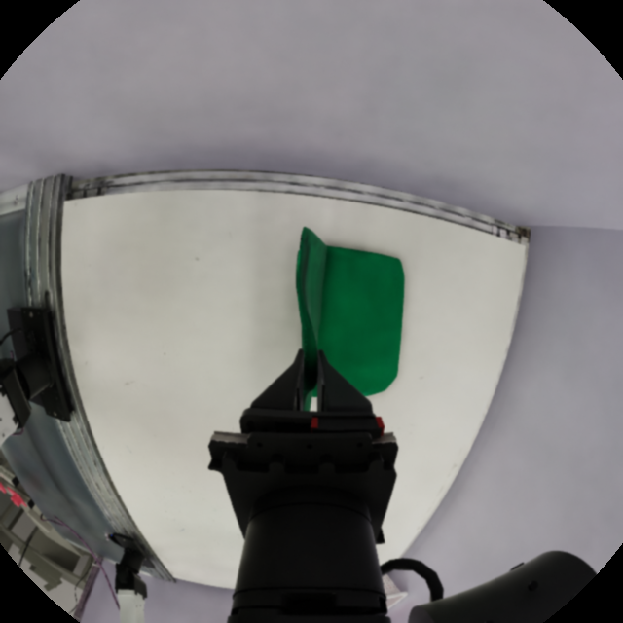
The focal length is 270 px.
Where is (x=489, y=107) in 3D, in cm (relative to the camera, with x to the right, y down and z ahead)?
(10.4, -11.9, 9.9)

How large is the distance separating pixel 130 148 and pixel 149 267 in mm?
145

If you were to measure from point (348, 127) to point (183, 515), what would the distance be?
0.671 metres

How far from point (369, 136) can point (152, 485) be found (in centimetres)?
61.5

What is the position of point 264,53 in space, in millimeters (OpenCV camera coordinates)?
(-24, -131, 89)

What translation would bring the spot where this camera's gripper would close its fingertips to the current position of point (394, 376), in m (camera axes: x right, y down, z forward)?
(0.110, 0.045, 0.143)

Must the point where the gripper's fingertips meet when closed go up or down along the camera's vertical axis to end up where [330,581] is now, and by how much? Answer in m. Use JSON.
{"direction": "down", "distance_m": 0.042}

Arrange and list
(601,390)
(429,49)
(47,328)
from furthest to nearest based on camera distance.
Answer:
(47,328) → (601,390) → (429,49)

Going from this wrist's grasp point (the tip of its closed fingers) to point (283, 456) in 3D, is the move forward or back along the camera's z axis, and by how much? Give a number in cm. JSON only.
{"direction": "back", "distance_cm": 9.5}

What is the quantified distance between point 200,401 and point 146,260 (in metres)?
0.198

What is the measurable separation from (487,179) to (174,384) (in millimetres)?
450

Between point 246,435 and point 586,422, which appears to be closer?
point 246,435

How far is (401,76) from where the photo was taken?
3.85 inches

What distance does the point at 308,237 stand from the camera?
0.631 ft

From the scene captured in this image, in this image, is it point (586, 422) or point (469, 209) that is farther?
point (469, 209)

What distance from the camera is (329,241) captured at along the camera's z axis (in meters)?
0.295

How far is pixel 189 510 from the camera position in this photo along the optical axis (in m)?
0.388

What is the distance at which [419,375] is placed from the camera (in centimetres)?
34.8

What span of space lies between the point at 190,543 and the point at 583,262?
0.936 meters

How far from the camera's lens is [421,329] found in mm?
331

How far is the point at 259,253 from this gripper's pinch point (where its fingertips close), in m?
0.157

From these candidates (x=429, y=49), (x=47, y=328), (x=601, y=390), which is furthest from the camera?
(x=47, y=328)

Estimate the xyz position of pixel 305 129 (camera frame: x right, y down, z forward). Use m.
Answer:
(-0.005, -0.152, 0.189)

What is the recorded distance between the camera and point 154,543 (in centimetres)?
42.6

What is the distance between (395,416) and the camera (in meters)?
0.361

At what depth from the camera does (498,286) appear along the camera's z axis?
0.328 metres

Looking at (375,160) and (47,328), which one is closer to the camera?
(375,160)
